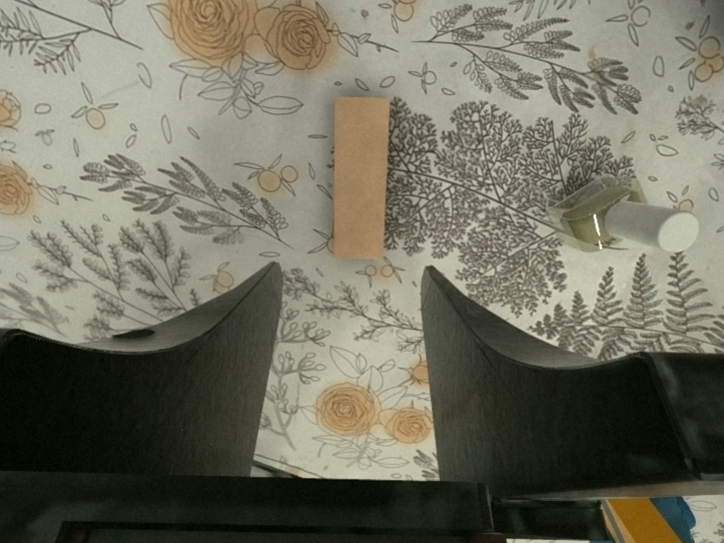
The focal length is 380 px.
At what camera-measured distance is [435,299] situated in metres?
0.122

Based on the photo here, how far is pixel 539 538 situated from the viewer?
6.8 cm

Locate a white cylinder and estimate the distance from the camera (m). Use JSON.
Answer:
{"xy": [639, 218], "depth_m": 0.145}

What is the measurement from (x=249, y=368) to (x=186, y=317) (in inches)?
1.14

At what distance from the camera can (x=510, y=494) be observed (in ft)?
0.214

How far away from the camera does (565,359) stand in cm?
6.5

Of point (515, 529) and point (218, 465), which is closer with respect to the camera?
point (515, 529)

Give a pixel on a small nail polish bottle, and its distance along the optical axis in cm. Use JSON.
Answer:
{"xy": [582, 206], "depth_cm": 17.5}

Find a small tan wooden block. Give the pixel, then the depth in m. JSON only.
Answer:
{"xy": [352, 173], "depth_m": 0.180}

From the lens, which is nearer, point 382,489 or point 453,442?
point 382,489

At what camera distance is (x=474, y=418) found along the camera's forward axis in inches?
3.25

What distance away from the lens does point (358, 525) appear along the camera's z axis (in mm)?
27

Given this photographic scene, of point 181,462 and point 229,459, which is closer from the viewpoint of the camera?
point 181,462

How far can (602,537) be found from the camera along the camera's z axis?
0.068 m

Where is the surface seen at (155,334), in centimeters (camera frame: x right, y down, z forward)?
(-4.2, 1.3, 7.7)

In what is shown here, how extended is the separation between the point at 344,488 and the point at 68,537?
0.020 m

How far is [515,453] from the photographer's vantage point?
62 mm

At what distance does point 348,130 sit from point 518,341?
130mm

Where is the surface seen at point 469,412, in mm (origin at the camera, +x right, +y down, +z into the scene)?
(25, 32, 86)
